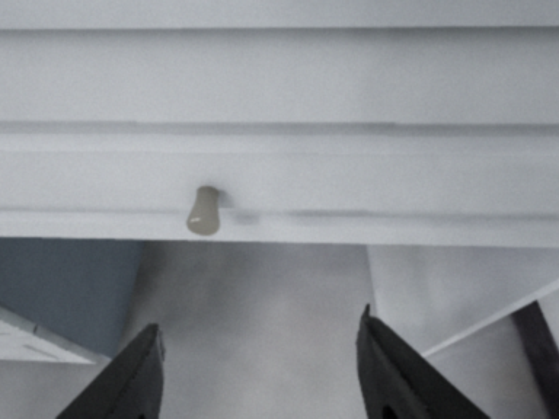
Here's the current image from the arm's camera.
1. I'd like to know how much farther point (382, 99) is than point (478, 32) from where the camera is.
2 cm
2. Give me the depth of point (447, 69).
13 cm
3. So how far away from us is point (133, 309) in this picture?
80 cm
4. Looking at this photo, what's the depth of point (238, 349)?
76 cm
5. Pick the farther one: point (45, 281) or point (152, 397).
point (45, 281)
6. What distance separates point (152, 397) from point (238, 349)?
74 cm
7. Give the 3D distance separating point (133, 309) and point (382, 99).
82 cm
